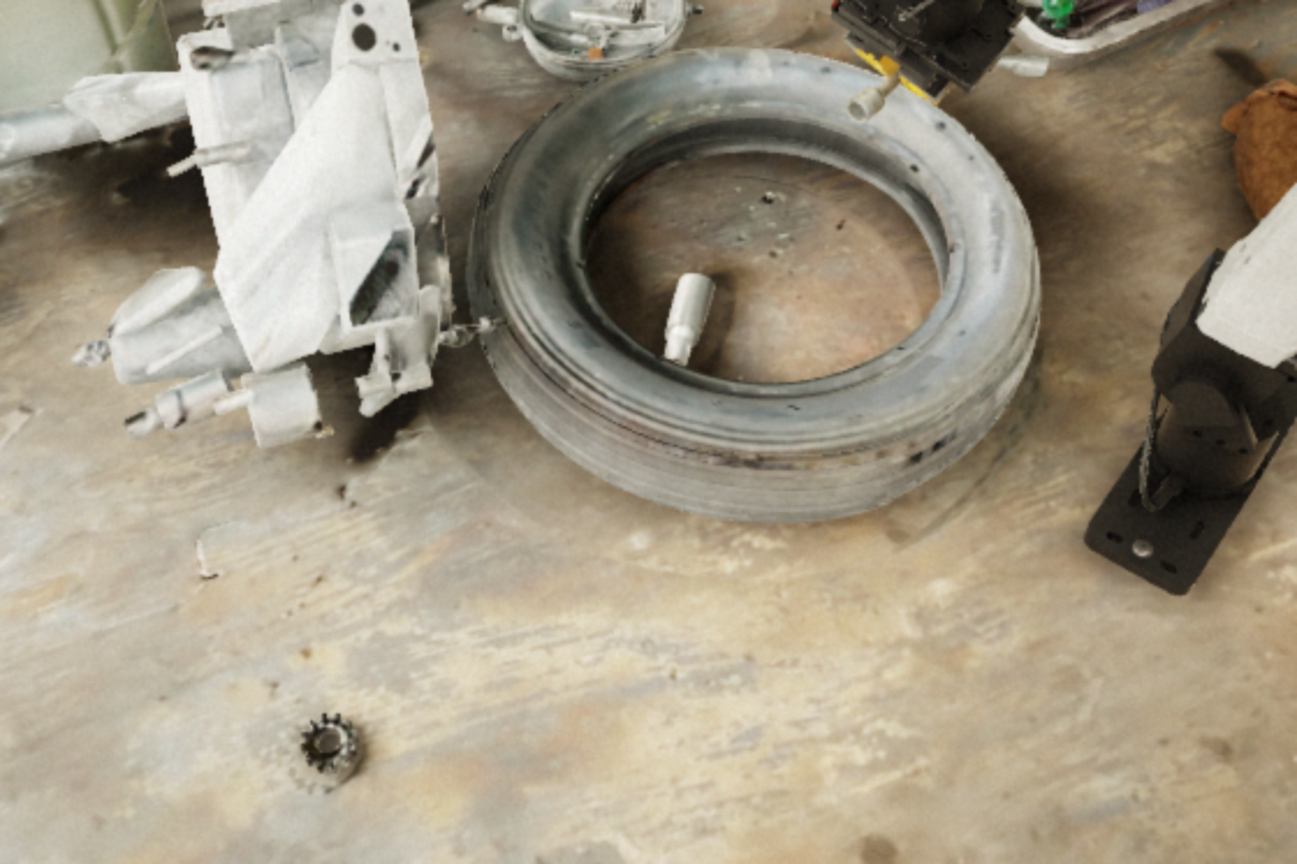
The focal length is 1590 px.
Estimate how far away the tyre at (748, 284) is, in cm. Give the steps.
True size ~ 37.6 cm
Edge pixels: (468, 284), (1039, 284)
Apparent size = 1039 - 468 = 571 px
Depth = focal length * true size / apparent size = 1590 * 37.6 / 571 = 104.7 cm
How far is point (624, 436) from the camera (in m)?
1.007
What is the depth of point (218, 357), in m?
1.019
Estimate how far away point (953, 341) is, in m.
1.023
